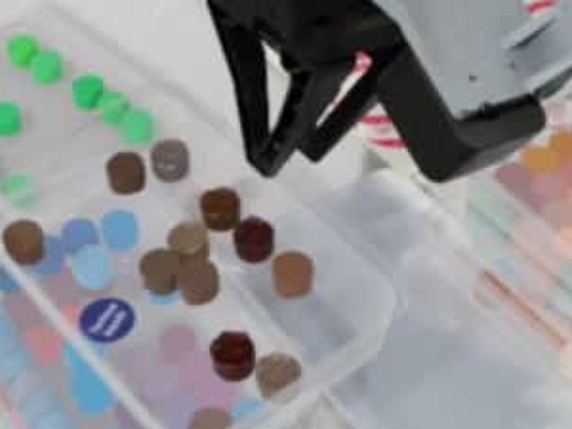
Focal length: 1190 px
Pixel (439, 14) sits 38.1 cm from the camera.
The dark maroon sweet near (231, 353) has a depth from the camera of 46.4 cm.
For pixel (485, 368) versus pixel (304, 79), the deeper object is pixel (485, 368).
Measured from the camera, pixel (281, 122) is 45.3 cm away.
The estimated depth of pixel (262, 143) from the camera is 47.4 cm.
